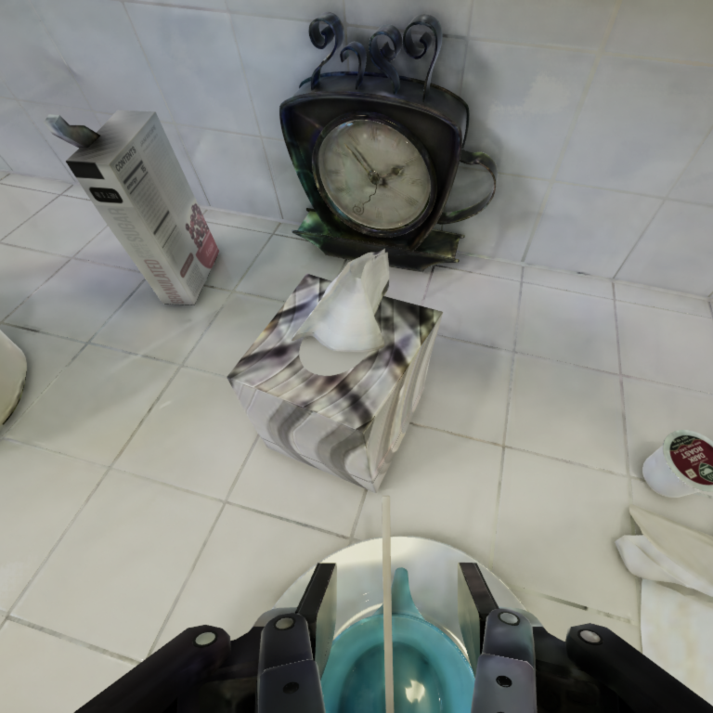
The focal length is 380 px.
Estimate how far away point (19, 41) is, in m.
0.423
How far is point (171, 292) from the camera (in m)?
0.430
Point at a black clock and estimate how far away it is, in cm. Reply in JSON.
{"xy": [352, 144], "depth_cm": 37.7}
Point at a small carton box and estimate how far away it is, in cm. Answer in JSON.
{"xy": [154, 187], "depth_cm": 36.6}
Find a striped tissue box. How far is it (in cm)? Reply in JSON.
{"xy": [291, 403], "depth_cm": 23.3}
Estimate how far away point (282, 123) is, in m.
0.372
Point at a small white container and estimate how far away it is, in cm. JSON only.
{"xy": [684, 460], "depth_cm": 30.4}
